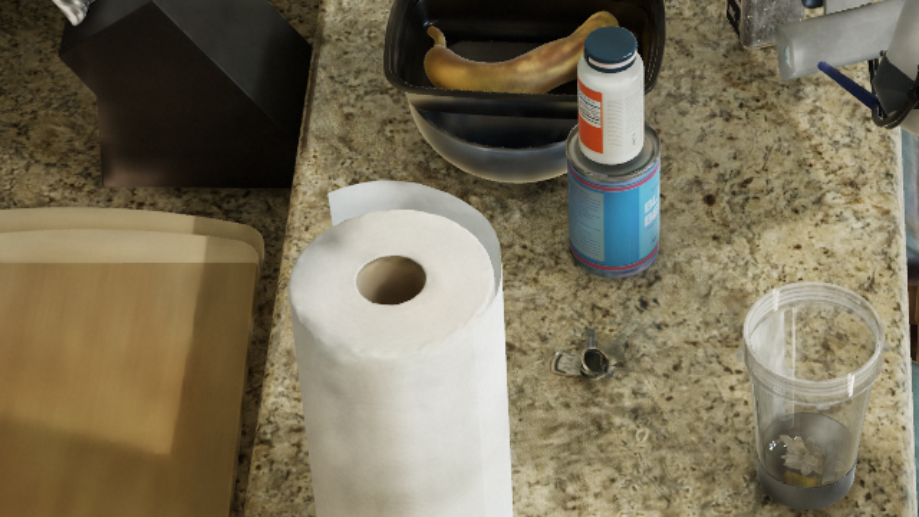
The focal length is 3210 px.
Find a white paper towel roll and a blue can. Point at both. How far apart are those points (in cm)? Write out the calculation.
White paper towel roll: at (409, 365), depth ≈ 214.1 cm
Blue can: at (618, 210), depth ≈ 251.1 cm
Gap in the image plane ≈ 19.1 cm
Depth gap = 251.1 - 214.1 = 37.0 cm
Total distance = sqrt(gap in the image plane^2 + depth gap^2) = sqrt(19.1^2 + 37.0^2) = 41.6 cm
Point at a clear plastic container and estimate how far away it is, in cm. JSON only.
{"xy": [812, 391], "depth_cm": 227.1}
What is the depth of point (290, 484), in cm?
242.8
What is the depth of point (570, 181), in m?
2.521
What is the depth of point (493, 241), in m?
2.225
